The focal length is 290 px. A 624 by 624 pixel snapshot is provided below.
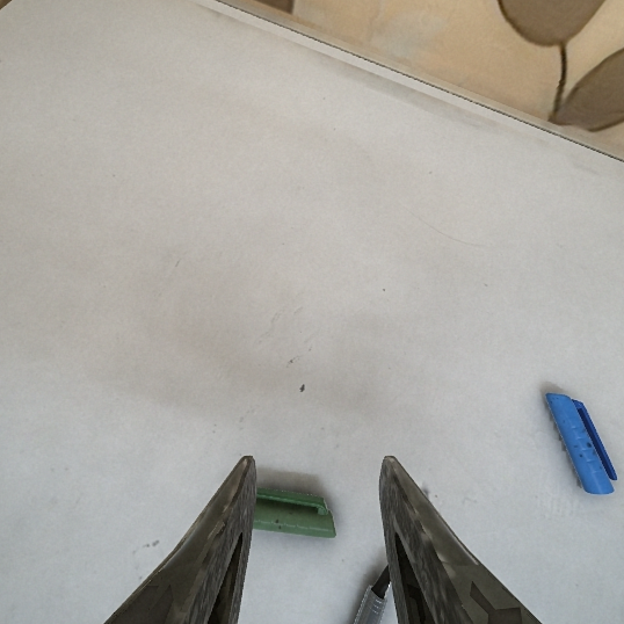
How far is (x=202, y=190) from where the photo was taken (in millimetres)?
204

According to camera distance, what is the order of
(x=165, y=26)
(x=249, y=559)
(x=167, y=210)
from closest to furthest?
(x=249, y=559), (x=167, y=210), (x=165, y=26)

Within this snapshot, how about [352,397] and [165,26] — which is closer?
[352,397]

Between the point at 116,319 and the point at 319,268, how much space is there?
126mm

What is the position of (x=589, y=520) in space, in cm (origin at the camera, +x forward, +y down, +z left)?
(15.8, 12.0, -16.1)

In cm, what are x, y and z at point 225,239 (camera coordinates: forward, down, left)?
(19.4, -4.8, 5.7)

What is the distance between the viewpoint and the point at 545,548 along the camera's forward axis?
152 mm

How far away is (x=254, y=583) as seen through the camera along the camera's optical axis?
0.455ft

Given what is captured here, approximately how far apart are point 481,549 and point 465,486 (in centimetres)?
3.0

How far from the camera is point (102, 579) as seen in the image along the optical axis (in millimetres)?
135

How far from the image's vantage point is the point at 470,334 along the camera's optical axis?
187 millimetres

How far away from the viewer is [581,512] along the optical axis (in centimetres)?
15.9

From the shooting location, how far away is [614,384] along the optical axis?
0.18 meters

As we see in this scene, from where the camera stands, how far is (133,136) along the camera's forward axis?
0.701 feet

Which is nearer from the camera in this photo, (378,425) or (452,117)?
(378,425)

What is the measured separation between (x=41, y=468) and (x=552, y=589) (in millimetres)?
273

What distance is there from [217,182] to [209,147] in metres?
0.03
